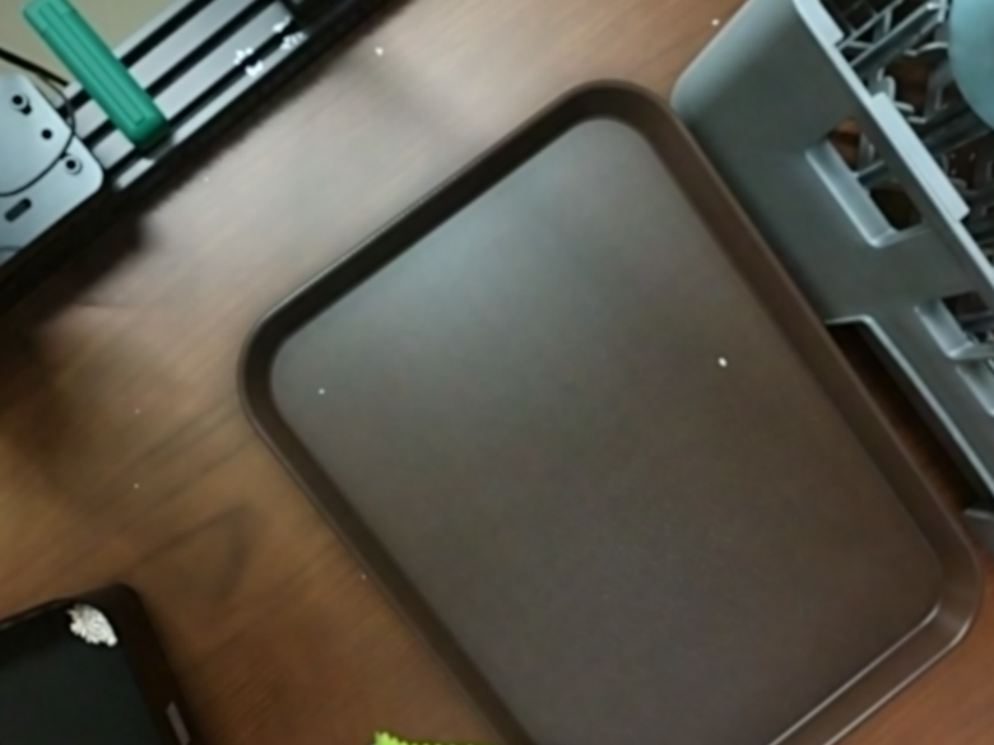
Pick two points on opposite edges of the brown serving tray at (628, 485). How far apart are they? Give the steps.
Physical size ≈ 30.3 cm
Edge pixels: (412, 634), (824, 326)
Size in the image = √((824 - 412)² + (634 - 326)²) = 514 px
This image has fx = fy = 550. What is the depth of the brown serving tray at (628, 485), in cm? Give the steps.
Distance = focal length · physical size / size in the image = 550 · 30.3 / 514 = 32.4 cm
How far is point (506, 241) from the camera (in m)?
0.32
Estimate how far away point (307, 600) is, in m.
0.33
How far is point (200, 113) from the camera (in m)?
0.30
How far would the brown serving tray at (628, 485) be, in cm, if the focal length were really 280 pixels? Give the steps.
Distance = focal length · physical size / size in the image = 280 · 30.3 / 514 = 16.5 cm
